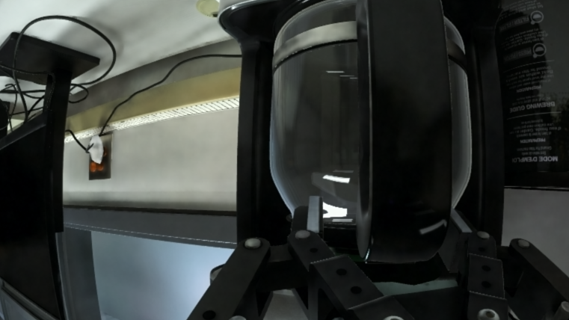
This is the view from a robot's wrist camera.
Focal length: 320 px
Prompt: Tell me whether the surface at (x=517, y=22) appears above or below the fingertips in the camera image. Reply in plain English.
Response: In the camera image, the surface at (x=517, y=22) is above the fingertips.

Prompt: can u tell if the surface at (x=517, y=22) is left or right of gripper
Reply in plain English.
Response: With respect to the fingers, the surface at (x=517, y=22) is located on the right.

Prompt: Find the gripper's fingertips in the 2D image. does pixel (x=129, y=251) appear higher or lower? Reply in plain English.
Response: In the 2D image, pixel (x=129, y=251) appears lower than the gripper's fingertips.

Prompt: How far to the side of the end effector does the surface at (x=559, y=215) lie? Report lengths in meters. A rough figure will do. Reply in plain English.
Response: With respect to the gripper tips, the lateral displacement of the surface at (x=559, y=215) is 0.28 m right.

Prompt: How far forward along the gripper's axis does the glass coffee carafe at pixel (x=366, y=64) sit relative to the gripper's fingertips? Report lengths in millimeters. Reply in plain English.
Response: The forward offset of the glass coffee carafe at pixel (x=366, y=64) from the gripper's fingertips along the gripper's axis is 24 mm.

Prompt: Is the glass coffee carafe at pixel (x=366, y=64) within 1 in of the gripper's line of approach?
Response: no

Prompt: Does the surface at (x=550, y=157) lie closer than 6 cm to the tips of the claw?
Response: no

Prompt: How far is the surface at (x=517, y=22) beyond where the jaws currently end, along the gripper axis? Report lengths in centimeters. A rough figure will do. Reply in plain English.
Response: Along where the gripper points, the separation between its tips and the surface at (x=517, y=22) is 9 cm.

